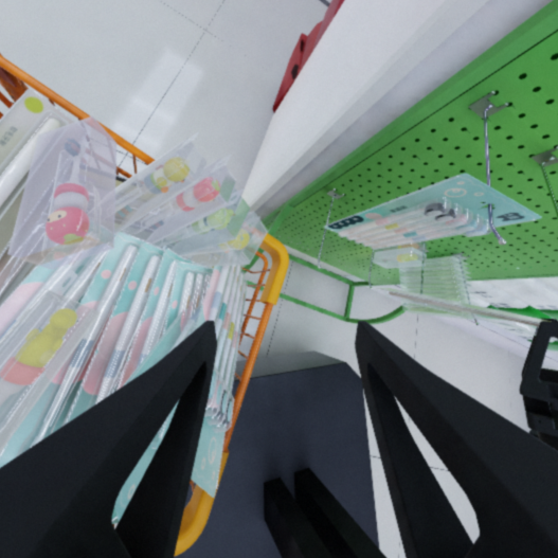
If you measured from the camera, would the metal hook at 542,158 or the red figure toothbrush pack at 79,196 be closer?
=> the red figure toothbrush pack
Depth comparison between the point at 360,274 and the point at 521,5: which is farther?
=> the point at 360,274
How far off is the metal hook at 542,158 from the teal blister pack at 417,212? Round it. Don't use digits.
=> eight inches
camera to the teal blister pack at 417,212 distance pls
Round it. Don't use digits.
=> eleven inches
